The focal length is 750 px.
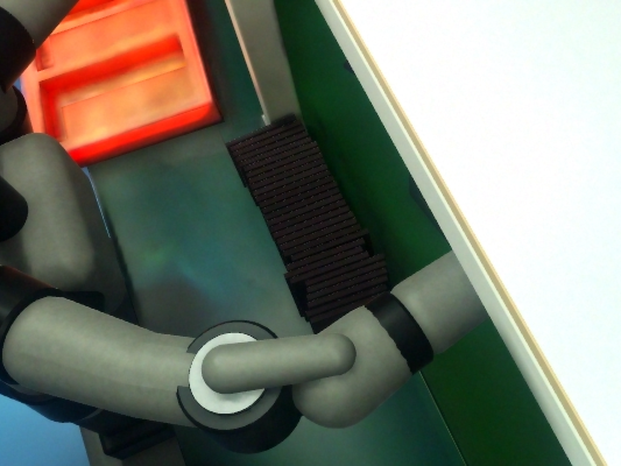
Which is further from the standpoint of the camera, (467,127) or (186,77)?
(186,77)

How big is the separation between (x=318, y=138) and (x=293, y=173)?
0.135 metres

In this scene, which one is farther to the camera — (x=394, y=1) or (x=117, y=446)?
(x=117, y=446)

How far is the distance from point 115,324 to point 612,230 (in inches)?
14.86

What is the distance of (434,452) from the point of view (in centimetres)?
80.9

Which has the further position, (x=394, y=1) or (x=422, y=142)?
(x=394, y=1)

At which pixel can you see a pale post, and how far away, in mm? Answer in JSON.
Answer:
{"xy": [247, 26], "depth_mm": 733}

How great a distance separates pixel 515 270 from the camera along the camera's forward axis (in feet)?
1.365

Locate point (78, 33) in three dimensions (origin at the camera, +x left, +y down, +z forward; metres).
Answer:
(0.324, -0.279, 1.046)

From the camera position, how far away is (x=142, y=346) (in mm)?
577

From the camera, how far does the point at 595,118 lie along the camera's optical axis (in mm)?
447

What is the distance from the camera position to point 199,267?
0.930 metres

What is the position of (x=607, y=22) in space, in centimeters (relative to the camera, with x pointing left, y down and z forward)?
(-18.6, -13.2, 47.3)

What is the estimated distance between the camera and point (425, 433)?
818mm

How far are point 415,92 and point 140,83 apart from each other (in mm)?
612

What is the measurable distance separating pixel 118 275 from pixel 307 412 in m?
0.364

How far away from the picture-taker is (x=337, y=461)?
81.7cm

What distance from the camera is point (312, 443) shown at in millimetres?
828
